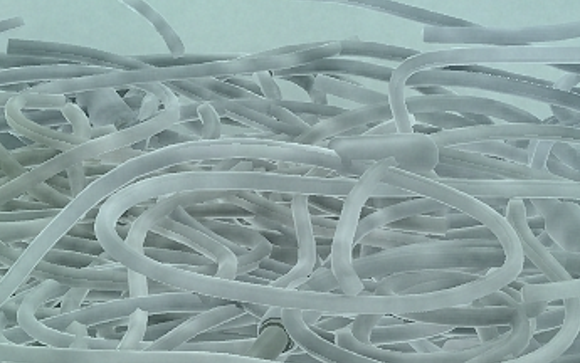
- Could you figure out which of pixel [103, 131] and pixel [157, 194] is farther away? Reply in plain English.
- Pixel [103, 131] is further away.
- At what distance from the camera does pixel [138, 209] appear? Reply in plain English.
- The camera is 0.547 m from pixel [138, 209].
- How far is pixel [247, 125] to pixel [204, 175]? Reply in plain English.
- Around 0.095 m, point to point.
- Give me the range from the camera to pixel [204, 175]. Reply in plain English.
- 0.492 m from the camera.
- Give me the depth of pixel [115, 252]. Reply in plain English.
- Close to 0.474 m.
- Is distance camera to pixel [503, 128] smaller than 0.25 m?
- no
